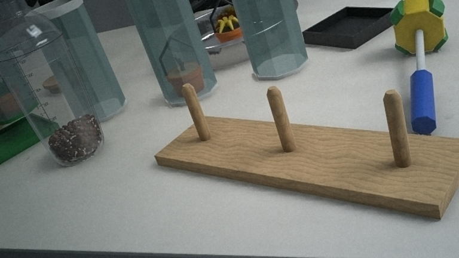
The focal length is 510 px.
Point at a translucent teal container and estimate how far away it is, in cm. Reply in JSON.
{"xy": [286, 45], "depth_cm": 69.3}
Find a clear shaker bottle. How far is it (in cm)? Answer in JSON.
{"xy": [50, 111], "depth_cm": 62.5}
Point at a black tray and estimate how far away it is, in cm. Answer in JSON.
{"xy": [352, 25], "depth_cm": 79.9}
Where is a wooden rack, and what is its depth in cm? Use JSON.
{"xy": [312, 163], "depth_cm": 48.0}
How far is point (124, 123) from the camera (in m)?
0.748
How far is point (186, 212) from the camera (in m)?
0.498
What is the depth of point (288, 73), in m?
0.710
